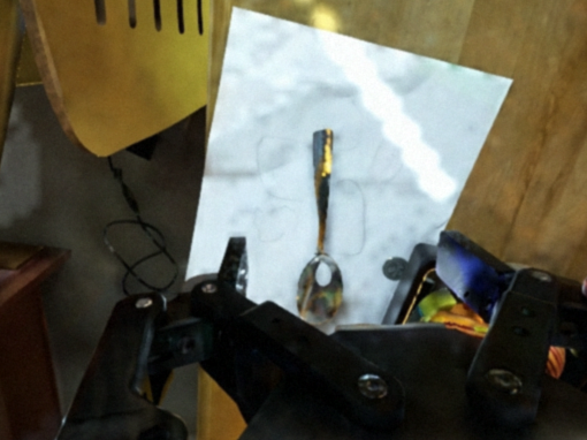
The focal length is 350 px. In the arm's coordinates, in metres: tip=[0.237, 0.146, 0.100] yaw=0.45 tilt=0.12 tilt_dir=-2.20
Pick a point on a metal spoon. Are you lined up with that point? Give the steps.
Metal spoon: pixel (317, 308)
Where the gripper would land: (324, 166)
Gap right in the picture ≈ -0.005 m
Gap up in the picture ≈ -0.142 m
Picture right, in the arm's axes = (cos(yaw), sin(yaw)) = (cos(0.45), sin(0.45)) = (0.900, 0.435)
Picture up, in the arm's axes = (-sin(yaw), cos(yaw)) = (-0.435, 0.900)
Move = gap right * picture right + gap up * picture up = -0.005 * (0.900, 0.435) + (-0.142) * (-0.435, 0.900) = (0.057, -0.130) m
Target = tip + move = (0.237, 0.146) + (0.057, -0.130) = (0.294, 0.016) m
Length of the move = sqrt(0.057^2 + (-0.130)^2) = 0.142 m
Lined up (within 0.02 m)? 0.142 >= 0.02, so no
